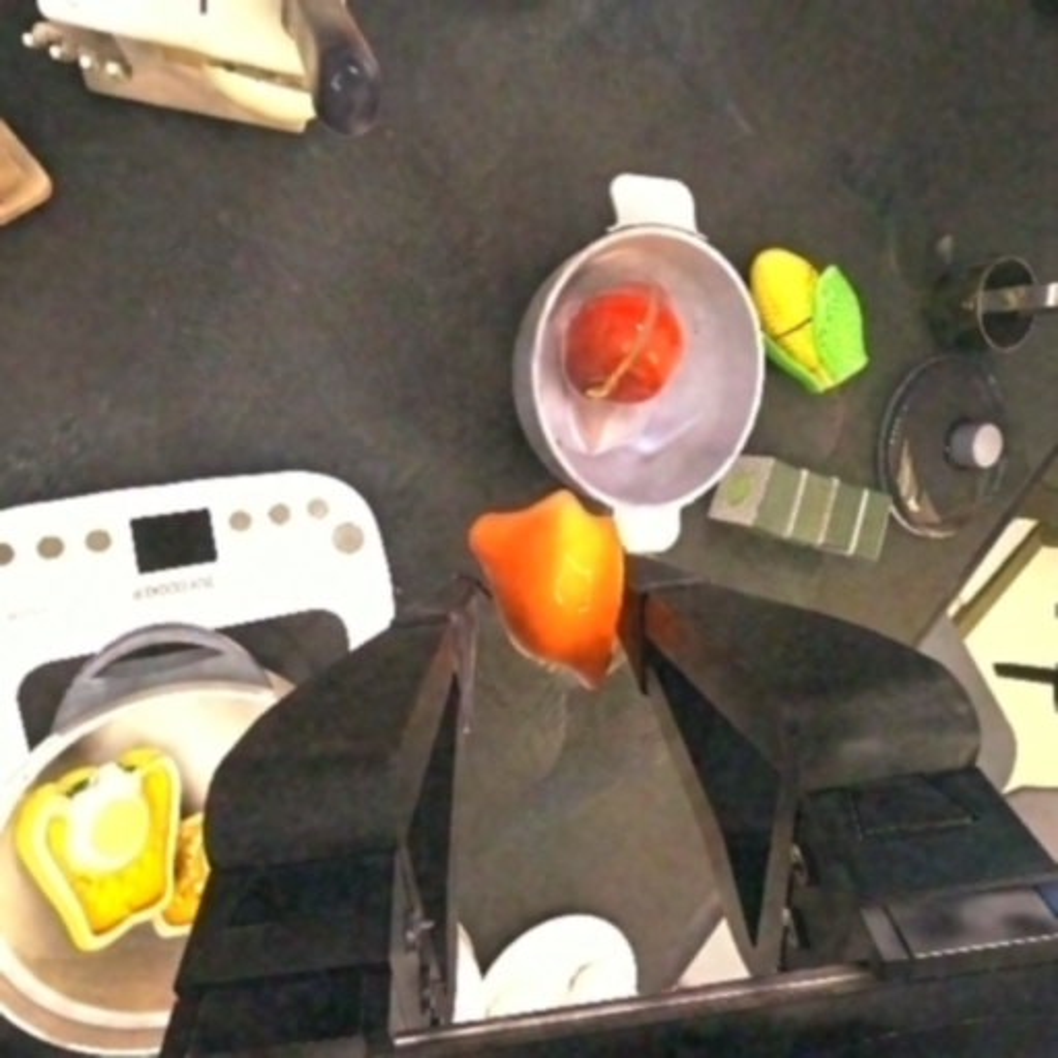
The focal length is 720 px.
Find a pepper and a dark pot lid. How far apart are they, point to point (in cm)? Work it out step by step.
Pepper: pixel (110, 827), depth ≈ 23.5 cm
Dark pot lid: pixel (935, 439), depth ≈ 44.0 cm
Difference across the image ≈ 41.4 cm
Depth difference = 44.0 − 23.5 = 20.5 cm
Total distance = √(difference across the image² + depth difference²) = √(41.4² + 20.5²) = 46.2 cm
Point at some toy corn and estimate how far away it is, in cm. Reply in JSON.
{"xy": [798, 344], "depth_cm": 36.8}
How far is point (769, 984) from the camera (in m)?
0.064
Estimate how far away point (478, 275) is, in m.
0.326
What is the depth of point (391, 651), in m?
0.107
